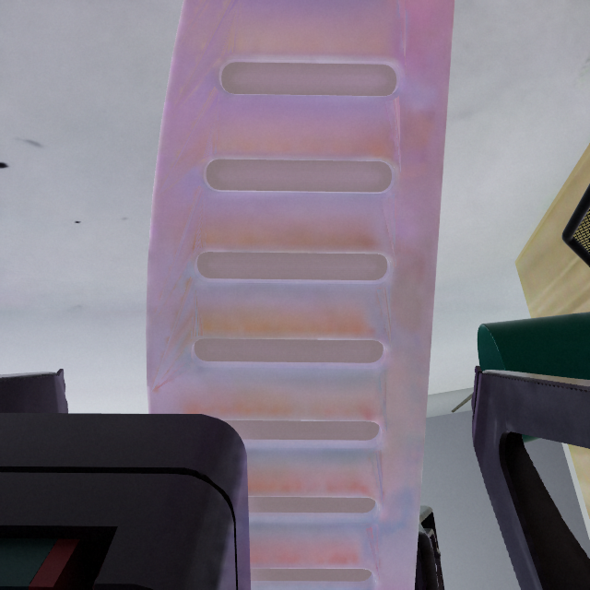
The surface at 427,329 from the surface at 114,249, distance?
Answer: 423mm.
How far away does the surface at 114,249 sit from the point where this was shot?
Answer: 497mm.
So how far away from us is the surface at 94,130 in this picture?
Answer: 338mm.
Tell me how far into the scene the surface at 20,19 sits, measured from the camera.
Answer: 255mm.
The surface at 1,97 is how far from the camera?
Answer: 300mm.
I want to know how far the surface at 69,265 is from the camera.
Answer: 514mm.
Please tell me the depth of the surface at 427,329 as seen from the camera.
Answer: 115mm.
